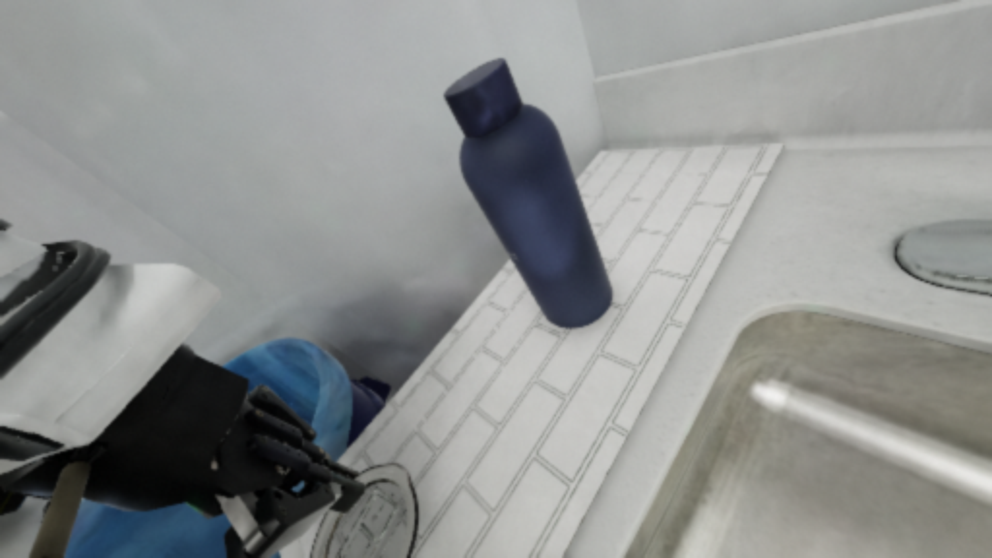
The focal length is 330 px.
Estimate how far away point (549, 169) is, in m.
0.211
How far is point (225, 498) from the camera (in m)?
0.169
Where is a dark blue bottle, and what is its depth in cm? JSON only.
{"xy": [522, 200], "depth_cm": 21.7}
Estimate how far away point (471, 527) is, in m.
0.241
